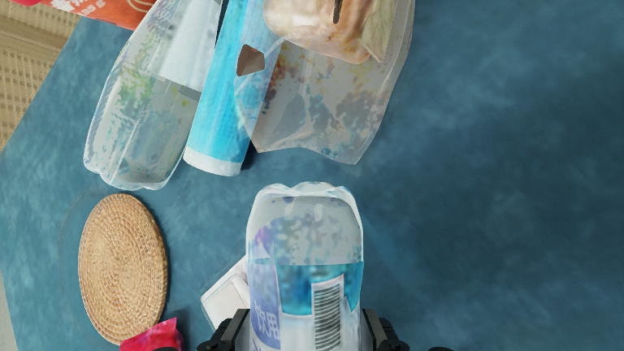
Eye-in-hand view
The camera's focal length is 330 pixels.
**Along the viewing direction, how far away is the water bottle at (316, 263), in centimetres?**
14.7 centimetres

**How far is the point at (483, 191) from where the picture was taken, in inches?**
7.5 inches

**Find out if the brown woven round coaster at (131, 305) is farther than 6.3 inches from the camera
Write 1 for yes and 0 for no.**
1

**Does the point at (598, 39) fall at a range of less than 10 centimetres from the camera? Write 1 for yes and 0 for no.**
0

